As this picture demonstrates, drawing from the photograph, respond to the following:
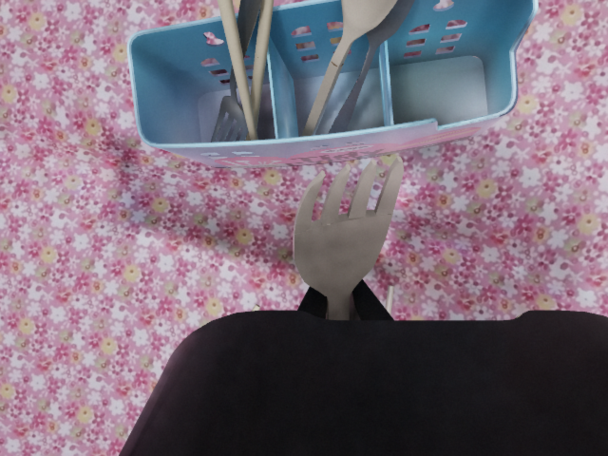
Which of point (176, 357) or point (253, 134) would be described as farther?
point (253, 134)

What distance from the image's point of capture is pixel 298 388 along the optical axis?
3.0 cm

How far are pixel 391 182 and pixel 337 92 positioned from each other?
0.780 ft

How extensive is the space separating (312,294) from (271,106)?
0.722ft

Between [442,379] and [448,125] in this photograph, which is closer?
[442,379]

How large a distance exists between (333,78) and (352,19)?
1.50 inches

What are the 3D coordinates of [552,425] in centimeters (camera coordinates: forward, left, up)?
(2.7, -1.5, -1.2)

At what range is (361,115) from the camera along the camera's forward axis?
0.323 meters

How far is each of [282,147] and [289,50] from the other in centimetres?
6.7

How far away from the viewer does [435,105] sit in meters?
0.316

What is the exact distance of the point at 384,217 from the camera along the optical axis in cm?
11.7

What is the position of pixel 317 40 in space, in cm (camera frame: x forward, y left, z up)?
(26.3, -0.8, 10.8)

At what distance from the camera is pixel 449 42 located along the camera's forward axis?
0.932ft

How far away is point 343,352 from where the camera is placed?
0.034m

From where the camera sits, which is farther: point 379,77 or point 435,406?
point 379,77

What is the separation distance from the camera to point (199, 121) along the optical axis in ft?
1.102

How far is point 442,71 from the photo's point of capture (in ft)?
1.031
